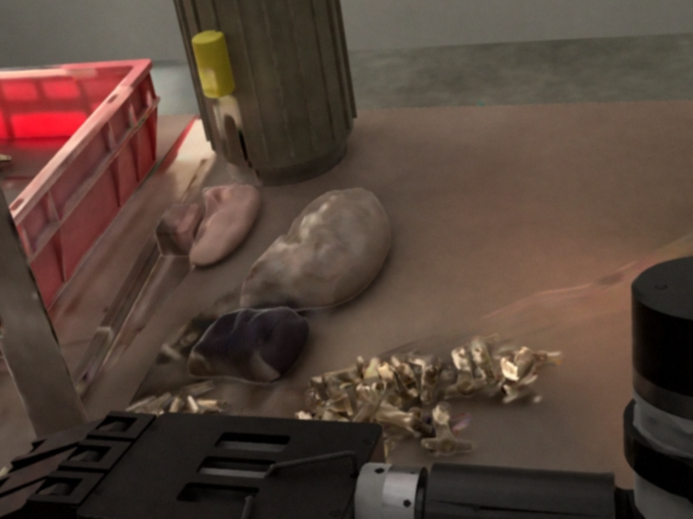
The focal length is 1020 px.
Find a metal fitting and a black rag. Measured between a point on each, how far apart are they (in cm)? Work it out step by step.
Metal fitting: pixel (483, 342), depth ≈ 80.2 cm
Black rag: pixel (265, 360), depth ≈ 81.8 cm
Offset in the image plane ≈ 17.1 cm
Depth offset = 81.8 - 80.2 = 1.6 cm
Distance = √(offset in the image plane² + depth offset²) = √(17.1² + 1.6²) = 17.2 cm
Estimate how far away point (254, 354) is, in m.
0.823
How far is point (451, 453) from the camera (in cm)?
72.7
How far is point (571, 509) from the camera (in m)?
0.448
